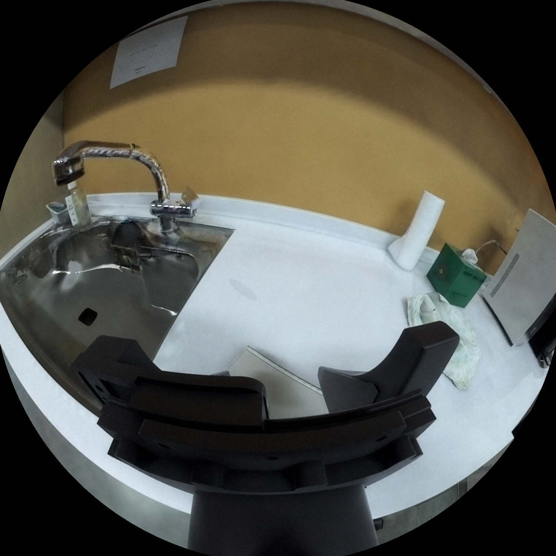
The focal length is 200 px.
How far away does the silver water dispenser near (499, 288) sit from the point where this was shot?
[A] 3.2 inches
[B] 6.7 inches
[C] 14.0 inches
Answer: C
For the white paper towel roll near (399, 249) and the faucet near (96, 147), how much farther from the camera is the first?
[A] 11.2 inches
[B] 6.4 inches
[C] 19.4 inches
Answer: A
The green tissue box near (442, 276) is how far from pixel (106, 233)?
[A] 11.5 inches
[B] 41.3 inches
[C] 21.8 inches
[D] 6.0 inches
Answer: B
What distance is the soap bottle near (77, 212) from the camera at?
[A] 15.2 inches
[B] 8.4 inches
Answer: A
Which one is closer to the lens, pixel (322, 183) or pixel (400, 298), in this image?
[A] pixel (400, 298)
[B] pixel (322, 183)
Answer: A
